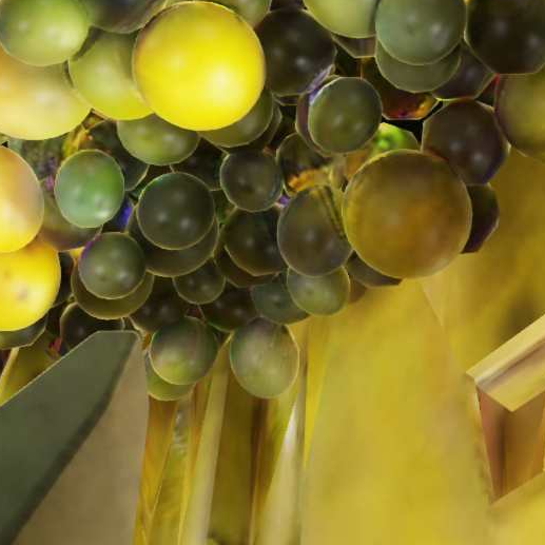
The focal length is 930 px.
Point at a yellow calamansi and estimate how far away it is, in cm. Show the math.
Pixel: (202, 88)
Edges: (132, 65), (265, 65)
Size in pixels = 265 - 132 = 133 px
True size ~ 2.7 cm
Depth = focal length * true size / size in pixels = 930 * 2.7 / 133 = 18.9 cm
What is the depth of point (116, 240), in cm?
23.0
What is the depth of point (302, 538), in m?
0.214
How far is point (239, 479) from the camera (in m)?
0.280
